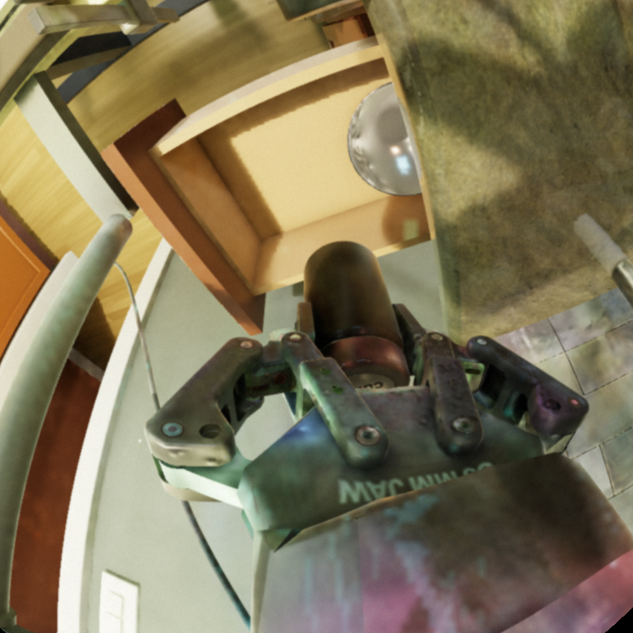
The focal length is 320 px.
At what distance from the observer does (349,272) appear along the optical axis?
0.162m

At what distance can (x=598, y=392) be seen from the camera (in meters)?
0.209

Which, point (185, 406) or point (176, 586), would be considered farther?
point (176, 586)

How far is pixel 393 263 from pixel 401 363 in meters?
0.311

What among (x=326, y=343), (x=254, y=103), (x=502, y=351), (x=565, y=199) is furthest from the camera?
(x=254, y=103)

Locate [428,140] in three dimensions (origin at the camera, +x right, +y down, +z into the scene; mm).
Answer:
(60, -91, 143)

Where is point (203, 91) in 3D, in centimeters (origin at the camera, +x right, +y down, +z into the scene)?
(-36.4, -71.3, 79.7)

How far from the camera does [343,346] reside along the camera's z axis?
0.130 meters

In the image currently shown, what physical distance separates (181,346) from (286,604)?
50.0 centimetres

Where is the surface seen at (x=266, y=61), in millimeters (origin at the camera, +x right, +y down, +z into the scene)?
(-149, -770, 741)

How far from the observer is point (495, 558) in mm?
26

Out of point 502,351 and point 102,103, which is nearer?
point 502,351

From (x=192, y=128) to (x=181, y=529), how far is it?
412 millimetres

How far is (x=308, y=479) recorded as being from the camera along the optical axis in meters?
0.065

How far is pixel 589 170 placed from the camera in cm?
14.6

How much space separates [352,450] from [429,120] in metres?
0.152

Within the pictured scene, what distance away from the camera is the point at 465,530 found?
0.103ft

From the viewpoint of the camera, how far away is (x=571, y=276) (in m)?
0.227

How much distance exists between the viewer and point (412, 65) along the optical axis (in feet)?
0.364

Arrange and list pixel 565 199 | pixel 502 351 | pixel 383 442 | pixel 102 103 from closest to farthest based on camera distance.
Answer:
pixel 383 442, pixel 502 351, pixel 565 199, pixel 102 103

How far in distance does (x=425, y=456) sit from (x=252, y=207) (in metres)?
0.359

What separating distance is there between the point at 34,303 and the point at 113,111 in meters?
0.897

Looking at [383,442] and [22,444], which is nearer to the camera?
[383,442]
